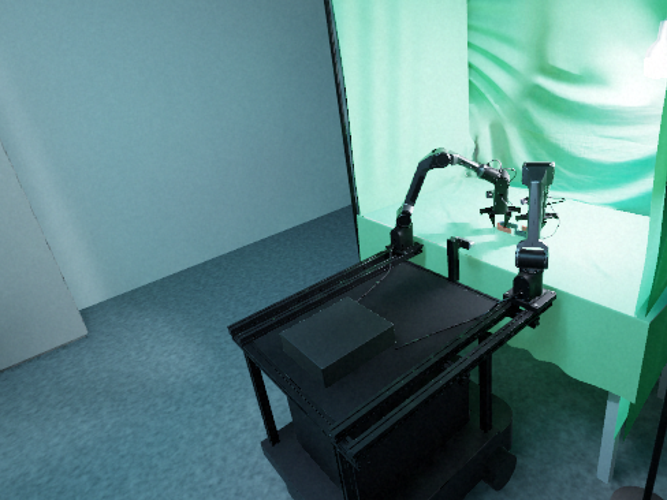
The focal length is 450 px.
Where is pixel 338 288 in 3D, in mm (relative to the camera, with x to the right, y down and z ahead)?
(23, 141, 1631)

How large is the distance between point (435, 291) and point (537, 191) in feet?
1.604

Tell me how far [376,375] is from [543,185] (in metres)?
0.754

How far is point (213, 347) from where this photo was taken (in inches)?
105.38

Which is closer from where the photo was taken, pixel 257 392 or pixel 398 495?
pixel 398 495

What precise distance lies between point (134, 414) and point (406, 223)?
163.0 cm

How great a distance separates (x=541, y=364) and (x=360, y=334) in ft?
4.206

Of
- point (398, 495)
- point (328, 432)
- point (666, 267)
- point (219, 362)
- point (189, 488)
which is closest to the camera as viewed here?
point (328, 432)

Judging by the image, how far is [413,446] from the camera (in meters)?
1.417

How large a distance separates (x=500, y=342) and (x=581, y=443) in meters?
0.830

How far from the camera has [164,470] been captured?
1.964 metres

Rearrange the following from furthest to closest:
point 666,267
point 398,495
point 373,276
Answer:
point 373,276, point 398,495, point 666,267

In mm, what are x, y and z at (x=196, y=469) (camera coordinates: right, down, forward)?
(-557, 904, 1940)

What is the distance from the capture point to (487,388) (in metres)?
1.447

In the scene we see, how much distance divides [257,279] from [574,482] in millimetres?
2353

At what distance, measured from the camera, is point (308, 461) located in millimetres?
1574

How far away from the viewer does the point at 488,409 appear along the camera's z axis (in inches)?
59.19

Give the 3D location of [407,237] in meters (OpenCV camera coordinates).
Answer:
(0.308, -0.053, 1.795)

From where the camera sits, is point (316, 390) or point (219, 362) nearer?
point (316, 390)

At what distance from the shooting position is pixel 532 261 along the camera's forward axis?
1303 millimetres

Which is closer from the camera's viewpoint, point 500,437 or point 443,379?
point 443,379

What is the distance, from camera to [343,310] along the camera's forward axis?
141.9cm

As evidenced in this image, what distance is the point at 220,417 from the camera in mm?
2177
